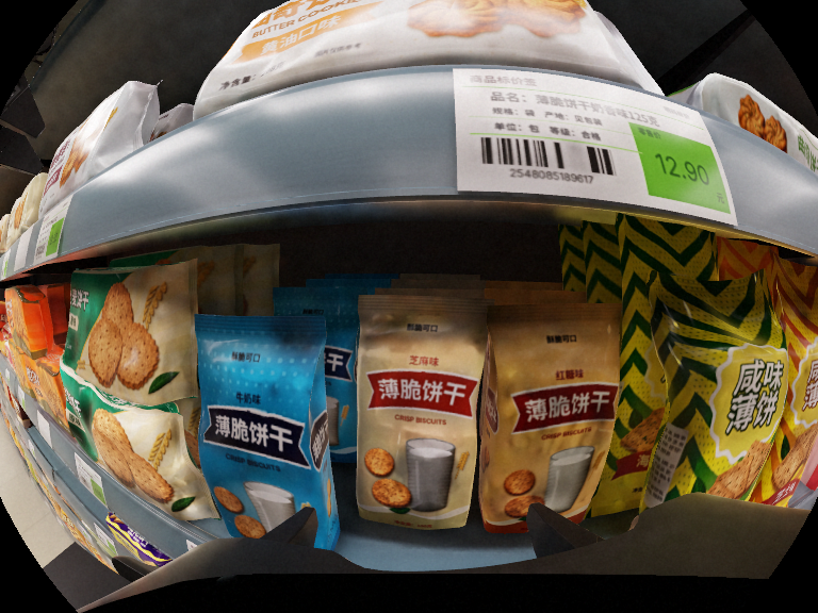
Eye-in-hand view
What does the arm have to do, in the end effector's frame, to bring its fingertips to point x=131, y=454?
Left by 21.5 cm, then down by 3.0 cm, then forward by 4.5 cm.
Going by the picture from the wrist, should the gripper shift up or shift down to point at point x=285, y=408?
Up.
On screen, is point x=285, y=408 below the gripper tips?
No.
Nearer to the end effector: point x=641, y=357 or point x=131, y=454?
Point x=641, y=357.
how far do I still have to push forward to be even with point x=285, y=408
Roughly 4.9 cm.
